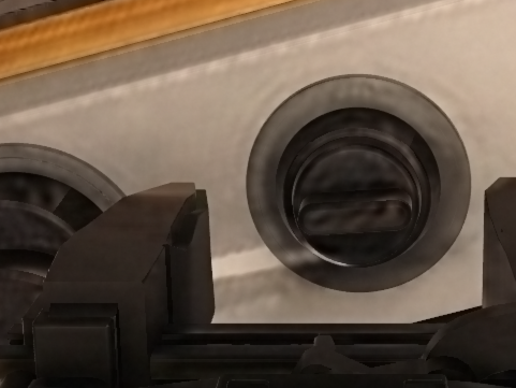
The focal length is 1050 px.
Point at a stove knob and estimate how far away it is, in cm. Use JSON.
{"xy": [368, 159], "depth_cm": 21.6}
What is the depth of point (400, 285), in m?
0.237
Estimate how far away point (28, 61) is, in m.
0.240
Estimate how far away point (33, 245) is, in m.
0.223
